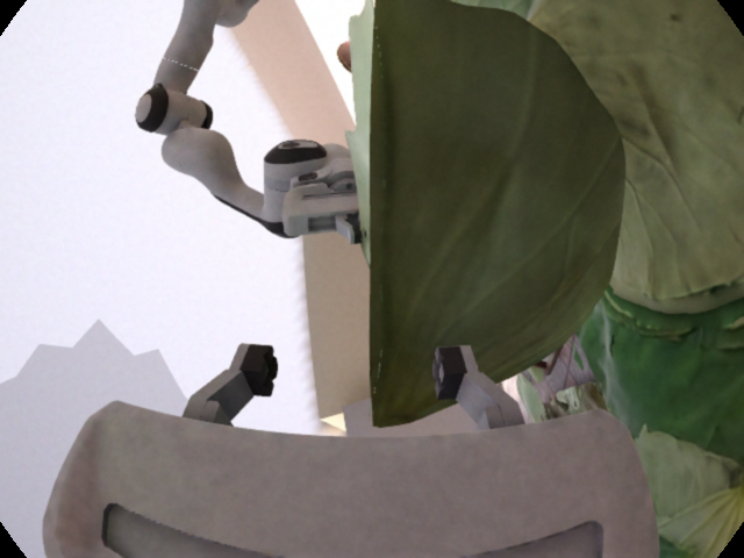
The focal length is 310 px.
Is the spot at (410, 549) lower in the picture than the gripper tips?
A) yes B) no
A
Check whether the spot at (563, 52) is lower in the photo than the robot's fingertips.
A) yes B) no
B
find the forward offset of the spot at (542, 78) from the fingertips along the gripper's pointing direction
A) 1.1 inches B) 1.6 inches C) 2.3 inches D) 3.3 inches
C
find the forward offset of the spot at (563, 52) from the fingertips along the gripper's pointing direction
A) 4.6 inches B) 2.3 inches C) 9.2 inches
B
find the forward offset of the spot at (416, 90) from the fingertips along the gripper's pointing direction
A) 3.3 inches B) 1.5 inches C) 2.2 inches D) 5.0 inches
C
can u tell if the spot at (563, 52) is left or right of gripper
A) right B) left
A
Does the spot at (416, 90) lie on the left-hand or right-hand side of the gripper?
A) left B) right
B
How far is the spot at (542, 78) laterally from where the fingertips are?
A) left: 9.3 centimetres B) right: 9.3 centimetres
B
